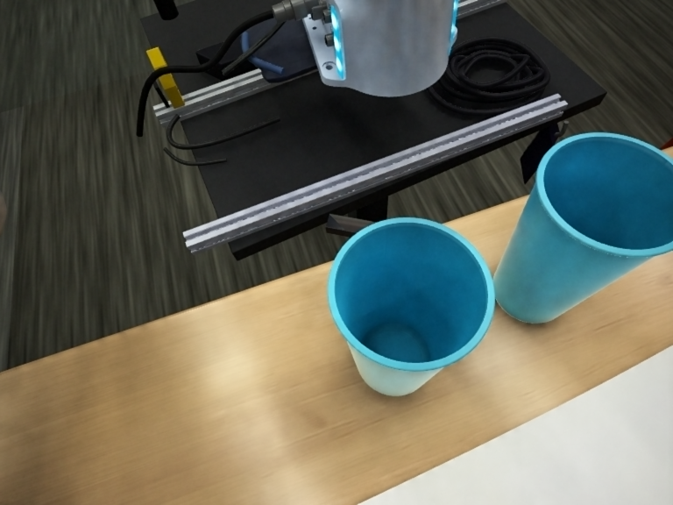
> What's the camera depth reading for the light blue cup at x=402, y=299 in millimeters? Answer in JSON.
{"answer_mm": 285}
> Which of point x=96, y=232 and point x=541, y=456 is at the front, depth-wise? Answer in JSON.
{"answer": "point x=541, y=456"}
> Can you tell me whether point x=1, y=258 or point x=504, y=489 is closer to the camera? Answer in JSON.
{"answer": "point x=504, y=489"}
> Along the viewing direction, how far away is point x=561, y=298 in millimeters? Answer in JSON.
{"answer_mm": 260}
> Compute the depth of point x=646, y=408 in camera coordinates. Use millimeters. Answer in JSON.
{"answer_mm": 284}
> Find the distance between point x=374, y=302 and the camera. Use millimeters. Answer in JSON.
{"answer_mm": 282}
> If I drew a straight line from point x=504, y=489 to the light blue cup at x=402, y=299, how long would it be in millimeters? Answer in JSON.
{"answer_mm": 136}
